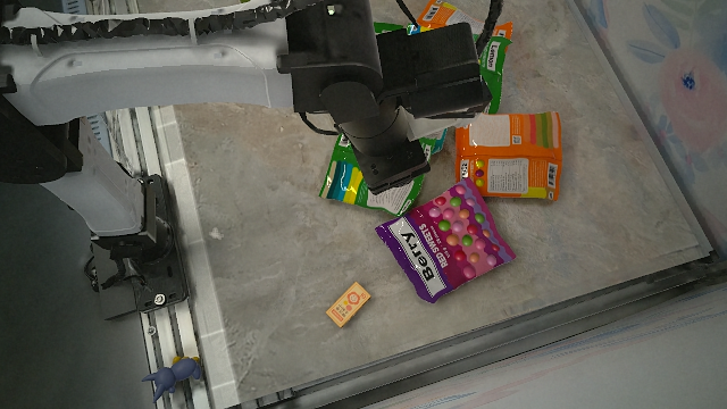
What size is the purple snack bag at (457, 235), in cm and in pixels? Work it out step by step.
True size ≈ 14.9 cm
Edge pixels: (401, 267), (492, 217)
Size in pixels = sqrt((492 - 401)^2 + (267 - 217)^2) = 104 px
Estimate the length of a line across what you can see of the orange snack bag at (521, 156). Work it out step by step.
True size ≈ 15.3 cm
Edge pixels: (456, 156), (562, 156)
Size in pixels = 562 - 456 = 106 px
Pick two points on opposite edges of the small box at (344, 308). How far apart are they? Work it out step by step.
True size ≈ 6.1 cm
Edge pixels: (333, 320), (364, 289)
Size in pixels = sqrt((364 - 333)^2 + (320 - 289)^2) = 44 px
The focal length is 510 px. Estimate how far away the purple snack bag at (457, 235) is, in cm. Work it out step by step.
Depth = focal length * true size / size in pixels = 510 * 14.9 / 104 = 73.1 cm
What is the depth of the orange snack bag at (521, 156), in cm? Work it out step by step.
Depth = focal length * true size / size in pixels = 510 * 15.3 / 106 = 73.6 cm
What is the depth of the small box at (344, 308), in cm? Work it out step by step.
Depth = focal length * true size / size in pixels = 510 * 6.1 / 44 = 70.7 cm
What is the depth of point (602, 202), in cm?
75.1
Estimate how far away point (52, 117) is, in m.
0.346
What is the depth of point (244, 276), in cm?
74.5
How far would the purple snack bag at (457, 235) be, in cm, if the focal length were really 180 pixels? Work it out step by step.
Depth = focal length * true size / size in pixels = 180 * 14.9 / 104 = 25.8 cm
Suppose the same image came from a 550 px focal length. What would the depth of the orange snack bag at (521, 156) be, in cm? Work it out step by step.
Depth = focal length * true size / size in pixels = 550 * 15.3 / 106 = 79.4 cm
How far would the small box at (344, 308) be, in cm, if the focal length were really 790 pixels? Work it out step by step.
Depth = focal length * true size / size in pixels = 790 * 6.1 / 44 = 109.5 cm
